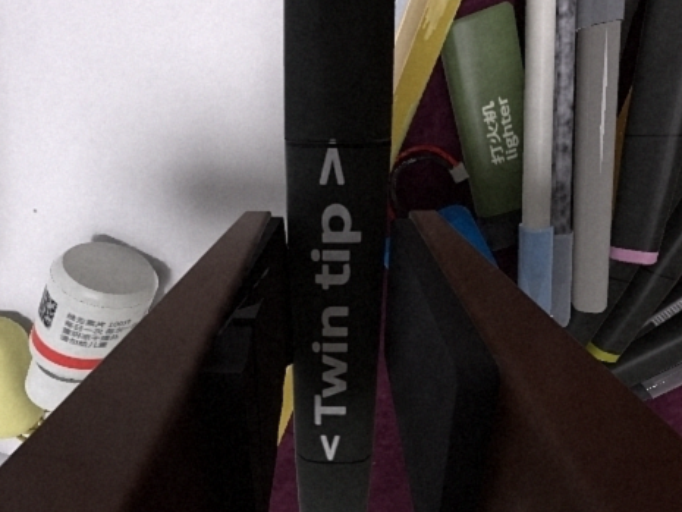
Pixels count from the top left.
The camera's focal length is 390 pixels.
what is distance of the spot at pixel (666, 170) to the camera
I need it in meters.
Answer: 0.125m
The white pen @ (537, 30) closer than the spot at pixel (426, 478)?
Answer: no
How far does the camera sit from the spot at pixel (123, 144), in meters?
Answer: 0.141m
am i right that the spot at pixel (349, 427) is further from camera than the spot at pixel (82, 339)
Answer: no
